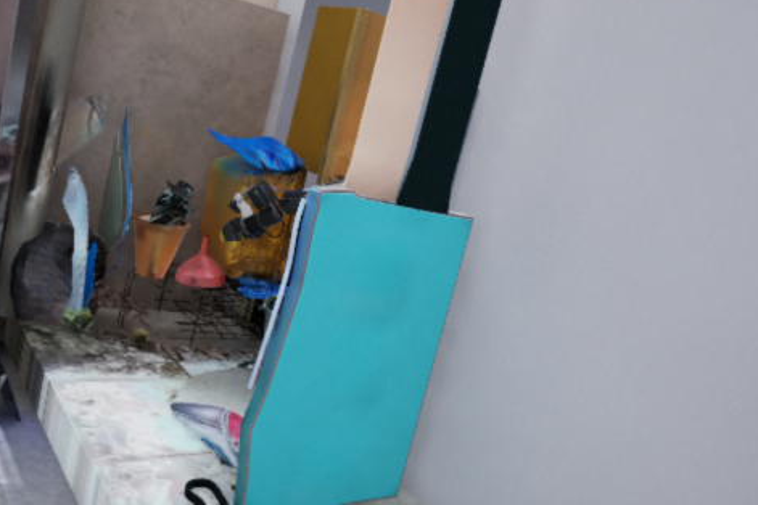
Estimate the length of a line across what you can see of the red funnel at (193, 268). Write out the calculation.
Actual size ≈ 12.7 cm
Endpoints: (175, 276), (214, 260)
Size in pixels = √((214 - 175)² + (276 - 260)²) = 42 px
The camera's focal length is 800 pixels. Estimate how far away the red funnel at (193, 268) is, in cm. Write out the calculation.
Depth = focal length × actual size / size in pixels = 800 × 12.7 / 42 = 241.9 cm
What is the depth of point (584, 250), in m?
1.552
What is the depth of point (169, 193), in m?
2.395
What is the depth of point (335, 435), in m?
1.681
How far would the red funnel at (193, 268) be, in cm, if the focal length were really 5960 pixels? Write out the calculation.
Depth = focal length × actual size / size in pixels = 5960 × 12.7 / 42 = 1802.2 cm
